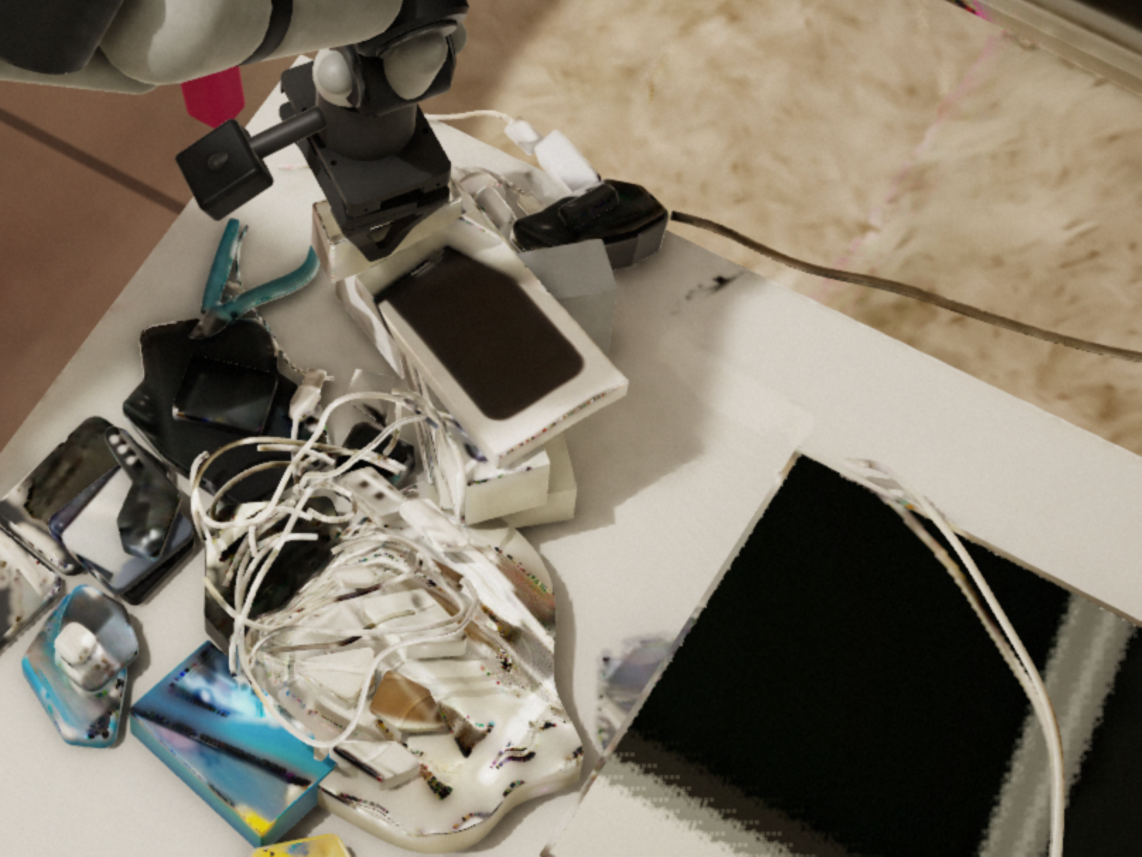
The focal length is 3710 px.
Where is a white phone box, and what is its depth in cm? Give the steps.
Position in the image: (502, 348)
Opposite edges: (428, 384), (548, 290)
Span in pixels = sqrt((548 - 428)^2 + (384 - 290)^2) = 152 px
True span: about 9.2 cm
Depth = focal length * true span / span in pixels = 3710 * 9.2 / 152 = 224.6 cm
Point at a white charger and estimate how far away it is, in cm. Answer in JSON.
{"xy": [557, 160], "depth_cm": 228.2}
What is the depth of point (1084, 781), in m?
2.067
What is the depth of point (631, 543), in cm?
216.7
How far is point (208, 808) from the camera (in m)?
2.059
